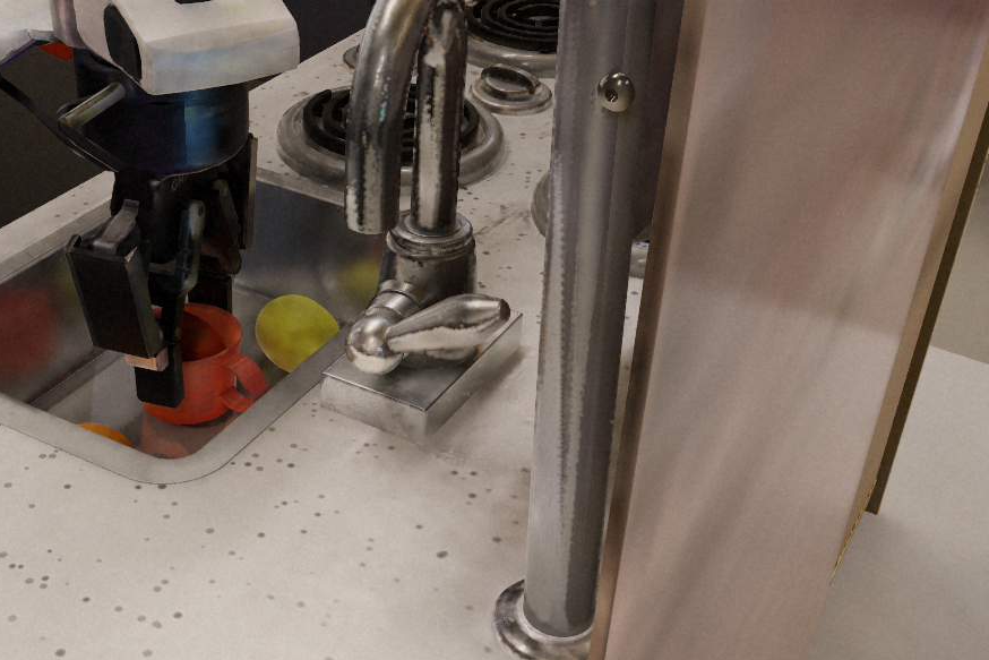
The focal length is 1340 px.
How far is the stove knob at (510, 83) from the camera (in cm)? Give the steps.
Physical size: about 4.2 cm
Edge pixels: (479, 77), (541, 89)
Size in the image = sqrt((541 - 479)^2 + (89 - 77)^2) = 63 px
Depth = focal length * physical size / size in the image = 1340 * 4.2 / 63 = 89.3 cm
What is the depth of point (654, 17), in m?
0.348
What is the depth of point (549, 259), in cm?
38.6
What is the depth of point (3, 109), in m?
2.151
